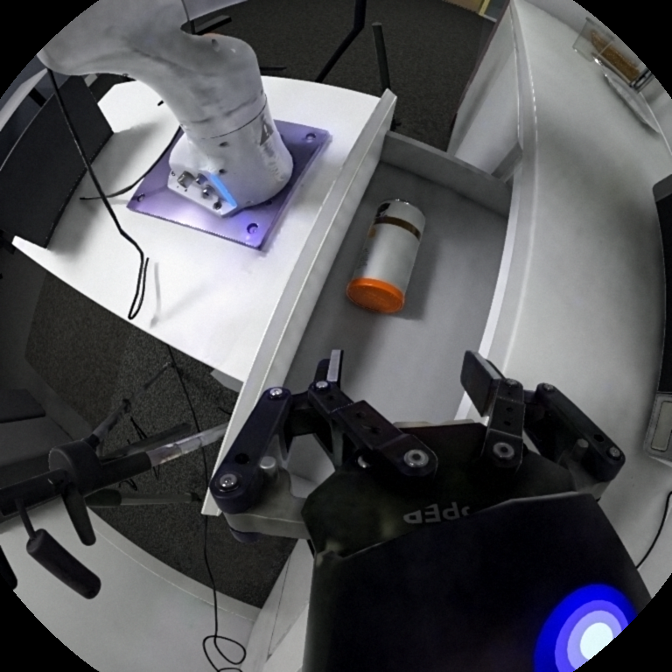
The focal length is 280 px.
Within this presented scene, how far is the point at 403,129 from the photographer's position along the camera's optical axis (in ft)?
3.946

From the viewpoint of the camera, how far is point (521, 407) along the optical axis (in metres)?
0.084

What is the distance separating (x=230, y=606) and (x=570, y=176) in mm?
1925

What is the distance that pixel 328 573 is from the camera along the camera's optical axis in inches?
1.58

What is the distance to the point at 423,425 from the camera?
9.2 centimetres

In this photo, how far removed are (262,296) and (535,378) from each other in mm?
345

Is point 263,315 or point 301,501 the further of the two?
point 263,315

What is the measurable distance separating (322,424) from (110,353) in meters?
1.474

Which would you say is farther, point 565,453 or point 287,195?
point 287,195

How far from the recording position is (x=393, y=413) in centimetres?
38.7

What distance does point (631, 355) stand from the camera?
0.205 meters

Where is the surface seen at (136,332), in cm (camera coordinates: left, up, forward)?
(93.0, 1.4, 109.9)

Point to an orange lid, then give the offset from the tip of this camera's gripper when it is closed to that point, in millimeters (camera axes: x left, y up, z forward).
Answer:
[364,297], offset (3, 65, 199)

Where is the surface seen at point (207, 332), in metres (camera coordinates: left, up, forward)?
(0.185, 0.004, 0.382)

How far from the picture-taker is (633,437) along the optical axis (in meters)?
0.197

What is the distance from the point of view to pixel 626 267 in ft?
0.704

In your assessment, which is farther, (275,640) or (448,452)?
(275,640)

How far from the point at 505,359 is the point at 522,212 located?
0.555ft
